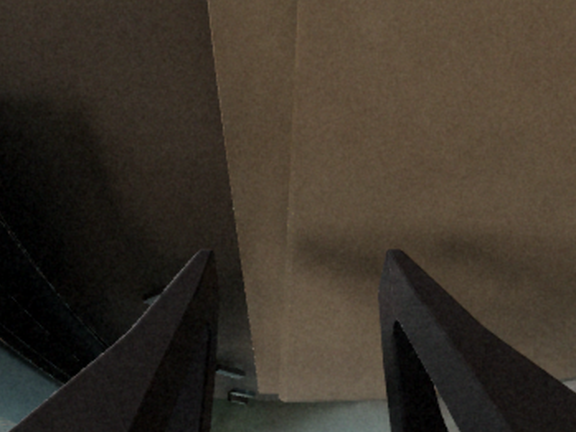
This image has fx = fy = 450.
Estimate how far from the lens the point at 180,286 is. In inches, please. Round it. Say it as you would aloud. three inches
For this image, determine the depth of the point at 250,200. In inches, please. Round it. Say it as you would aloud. four inches
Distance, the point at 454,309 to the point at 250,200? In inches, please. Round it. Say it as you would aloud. two inches
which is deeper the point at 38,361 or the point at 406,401 the point at 38,361
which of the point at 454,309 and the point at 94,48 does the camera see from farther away the point at 94,48
